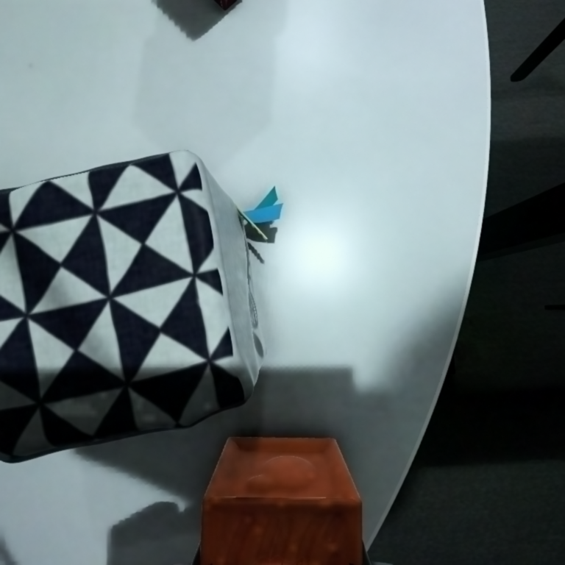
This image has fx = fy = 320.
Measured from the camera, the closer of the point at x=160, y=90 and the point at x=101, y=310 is the point at x=101, y=310.
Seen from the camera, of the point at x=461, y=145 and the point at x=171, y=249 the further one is the point at x=461, y=145.
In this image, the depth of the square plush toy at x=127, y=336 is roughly 9.2 cm.
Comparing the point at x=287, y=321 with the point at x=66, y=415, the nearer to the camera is the point at x=66, y=415.
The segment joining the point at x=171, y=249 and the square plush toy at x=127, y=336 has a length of 2.8 cm.
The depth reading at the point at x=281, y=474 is 12.7 cm.
